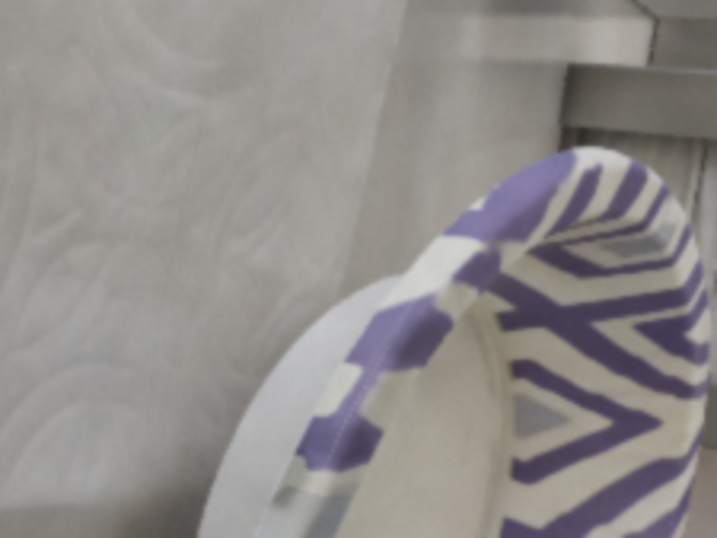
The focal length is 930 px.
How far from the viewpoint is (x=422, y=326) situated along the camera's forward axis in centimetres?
11.0

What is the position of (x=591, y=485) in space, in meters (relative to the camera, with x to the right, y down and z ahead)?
(0.049, 0.048, 0.213)

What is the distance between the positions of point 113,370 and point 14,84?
51 mm

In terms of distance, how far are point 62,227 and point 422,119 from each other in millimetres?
143

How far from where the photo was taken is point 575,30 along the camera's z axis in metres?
0.386

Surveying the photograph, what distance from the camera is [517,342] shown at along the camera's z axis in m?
0.201

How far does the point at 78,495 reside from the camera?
14.2cm

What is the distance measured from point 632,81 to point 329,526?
1.004ft

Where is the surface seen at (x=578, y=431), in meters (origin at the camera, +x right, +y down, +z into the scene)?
(0.046, 0.035, 0.210)

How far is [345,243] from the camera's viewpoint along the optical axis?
8.92 inches

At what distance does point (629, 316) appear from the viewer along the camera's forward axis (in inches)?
7.46

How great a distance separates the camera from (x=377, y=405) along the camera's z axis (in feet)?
0.350

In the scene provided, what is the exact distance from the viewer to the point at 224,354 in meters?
0.185

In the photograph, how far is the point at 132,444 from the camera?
155 millimetres

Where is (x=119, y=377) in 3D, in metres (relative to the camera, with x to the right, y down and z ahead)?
(-0.041, 0.018, 0.152)
